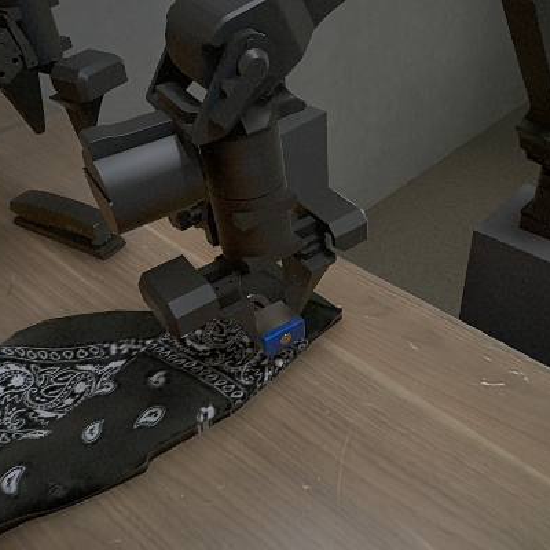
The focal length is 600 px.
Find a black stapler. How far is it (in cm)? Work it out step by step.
Location: (33, 204)
Edge pixels: (12, 199), (126, 245)
Apparent size = sqrt((126 - 12)^2 + (245 - 199)^2) = 123 px
True size ≈ 15.2 cm
Depth = focal length * true size / apparent size = 600 * 15.2 / 123 = 74.1 cm
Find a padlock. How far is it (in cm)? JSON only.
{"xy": [289, 326], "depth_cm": 52.4}
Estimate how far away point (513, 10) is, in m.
0.512
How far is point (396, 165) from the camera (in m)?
2.351
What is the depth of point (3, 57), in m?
0.522
